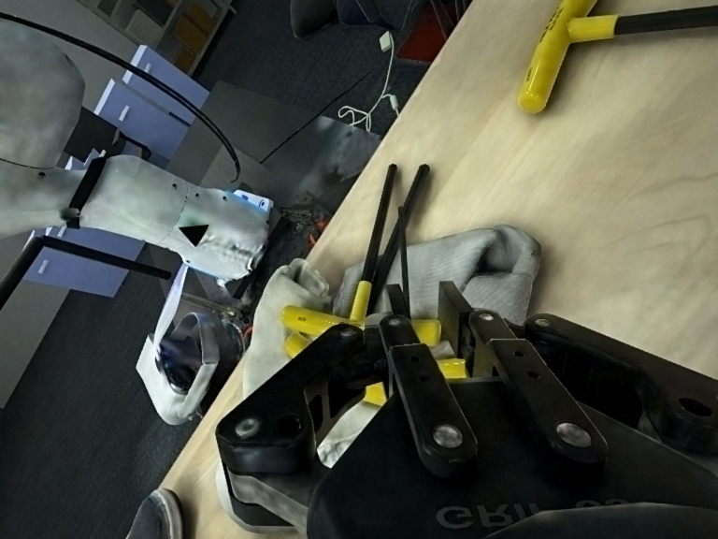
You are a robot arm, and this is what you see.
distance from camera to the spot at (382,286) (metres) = 0.28
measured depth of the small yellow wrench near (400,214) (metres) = 0.23
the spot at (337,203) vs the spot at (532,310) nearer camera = spot at (532,310)
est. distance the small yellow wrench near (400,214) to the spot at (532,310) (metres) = 0.11
